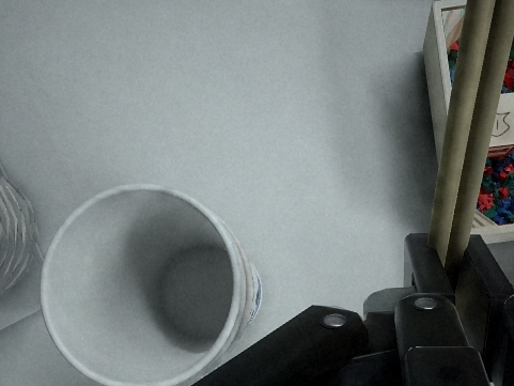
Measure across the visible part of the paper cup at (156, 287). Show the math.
True span ≈ 8.9 cm
Edges: (39, 287), (241, 287)
Span in pixels = 241 - 39 = 202 px
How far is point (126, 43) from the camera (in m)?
0.43
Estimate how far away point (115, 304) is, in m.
0.34
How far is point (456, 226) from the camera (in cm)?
15.3
